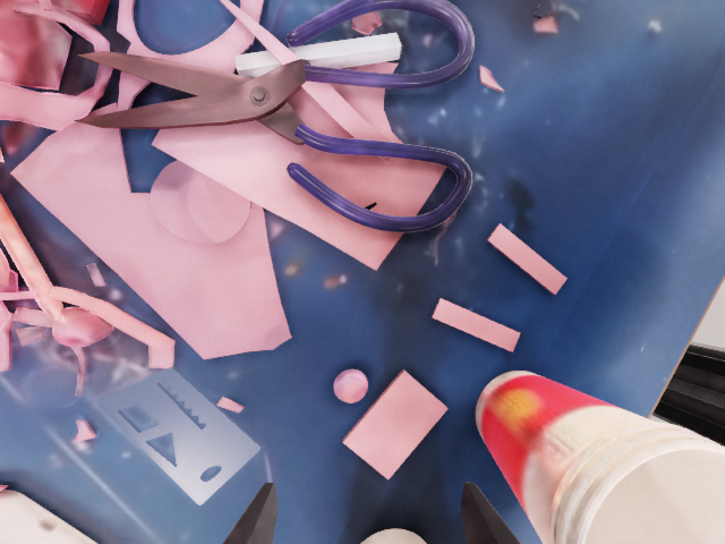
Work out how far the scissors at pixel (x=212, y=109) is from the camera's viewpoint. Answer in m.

About 0.15 meters

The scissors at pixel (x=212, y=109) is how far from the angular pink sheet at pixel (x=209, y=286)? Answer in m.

About 0.09 meters

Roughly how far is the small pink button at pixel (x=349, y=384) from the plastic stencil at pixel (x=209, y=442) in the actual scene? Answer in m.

About 0.08 meters

